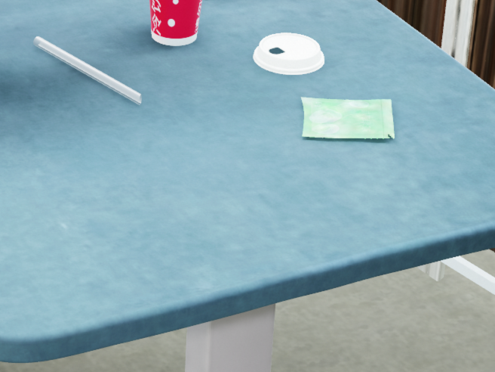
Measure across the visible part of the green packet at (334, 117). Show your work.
True size ≈ 9.4 cm
Edge pixels: (304, 117), (392, 119)
Size in the image = √((392 - 304)² + (119 - 117)²) = 88 px
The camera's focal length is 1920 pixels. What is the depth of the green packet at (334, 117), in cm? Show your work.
Depth = focal length · true size / size in the image = 1920 · 9.4 / 88 = 205.1 cm
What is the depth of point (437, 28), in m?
2.97
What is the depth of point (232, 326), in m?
1.98
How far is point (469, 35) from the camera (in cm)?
290.5
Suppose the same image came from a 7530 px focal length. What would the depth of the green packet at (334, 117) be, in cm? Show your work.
Depth = focal length · true size / size in the image = 7530 · 9.4 / 88 = 804.3 cm
